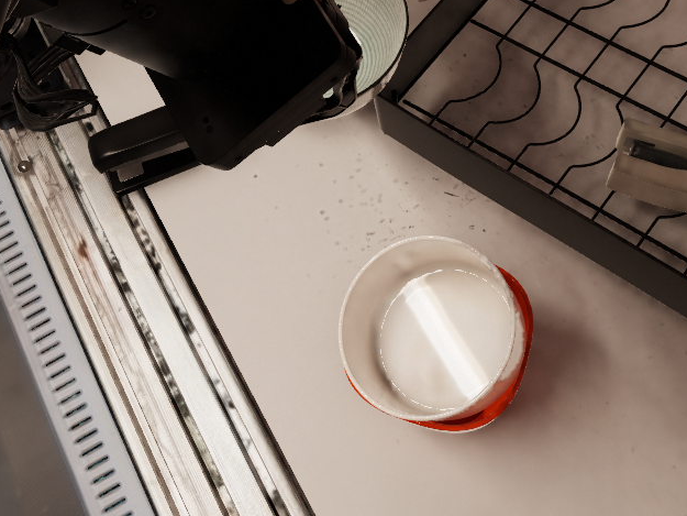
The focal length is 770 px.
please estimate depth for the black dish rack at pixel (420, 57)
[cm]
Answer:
58.7cm
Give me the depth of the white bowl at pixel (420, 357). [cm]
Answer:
48.5cm
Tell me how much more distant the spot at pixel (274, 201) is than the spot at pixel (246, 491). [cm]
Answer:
8.5cm
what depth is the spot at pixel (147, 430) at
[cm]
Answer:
56.1cm
